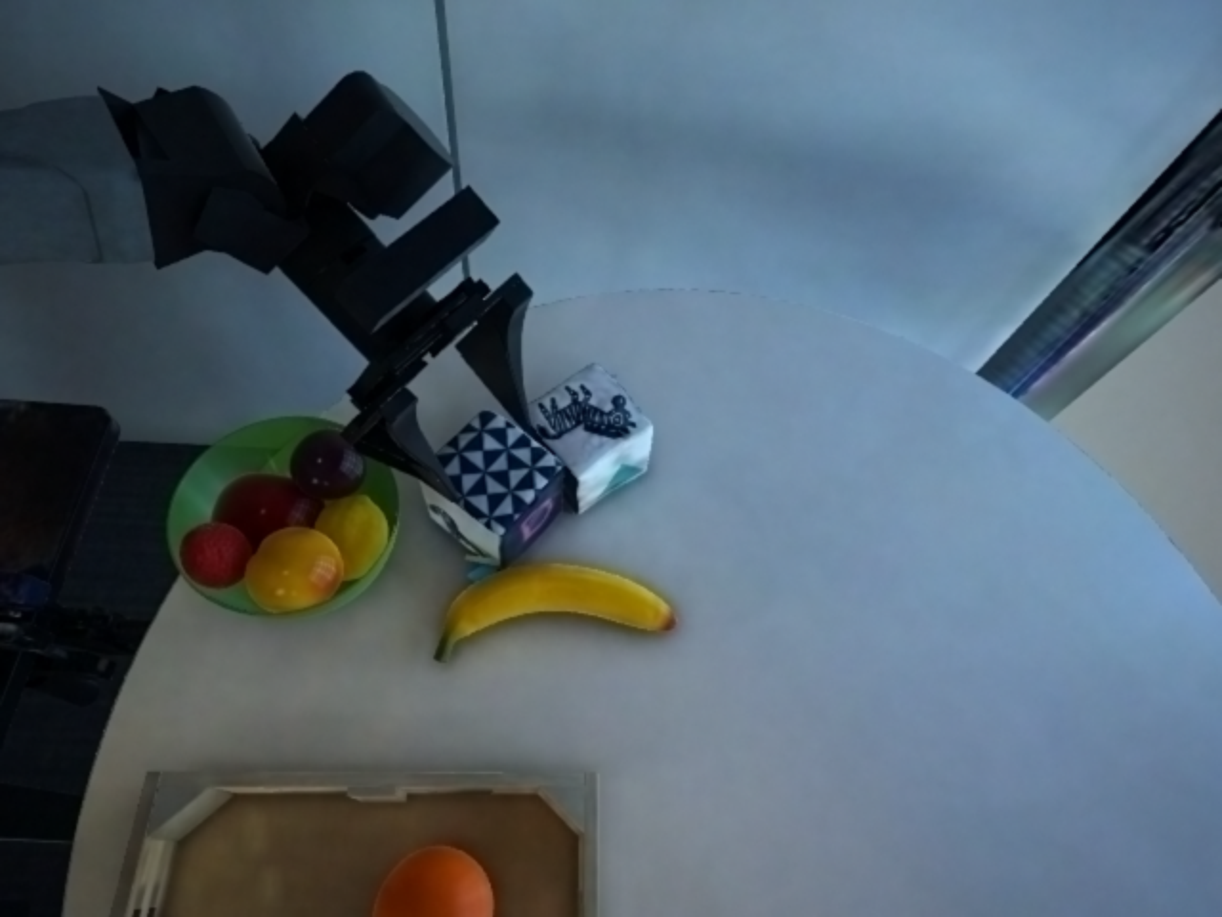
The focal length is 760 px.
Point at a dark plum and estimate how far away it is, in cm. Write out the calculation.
Location: (333, 459)
Opposite edges: (301, 439), (353, 494)
Apparent size = √((353 − 301)² + (494 − 439)²) = 76 px
Actual size ≈ 5.2 cm
Depth = focal length × actual size ÷ apparent size = 760 × 5.2 ÷ 76 = 52.0 cm
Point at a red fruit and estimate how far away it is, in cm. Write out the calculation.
Location: (216, 560)
Opposite edges: (204, 586), (224, 523)
Apparent size = √((224 − 204)² + (586 − 523)²) = 66 px
Actual size ≈ 4.2 cm
Depth = focal length × actual size ÷ apparent size = 760 × 4.2 ÷ 66 = 48.4 cm
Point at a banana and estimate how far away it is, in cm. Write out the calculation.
Location: (535, 587)
Opposite edges: (444, 619), (647, 590)
Apparent size = √((647 − 444)² + (619 − 590)²) = 205 px
Actual size ≈ 15.4 cm
Depth = focal length × actual size ÷ apparent size = 760 × 15.4 ÷ 205 = 57.1 cm
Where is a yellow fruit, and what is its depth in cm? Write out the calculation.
Location: (308, 566)
Opposite edges: (279, 529), (305, 607)
Apparent size = √((305 − 279)² + (607 − 529)²) = 82 px
Actual size ≈ 5.4 cm
Depth = focal length × actual size ÷ apparent size = 760 × 5.4 ÷ 82 = 50.0 cm
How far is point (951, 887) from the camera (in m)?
0.538
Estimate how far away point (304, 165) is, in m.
0.409
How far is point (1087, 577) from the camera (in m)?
0.665
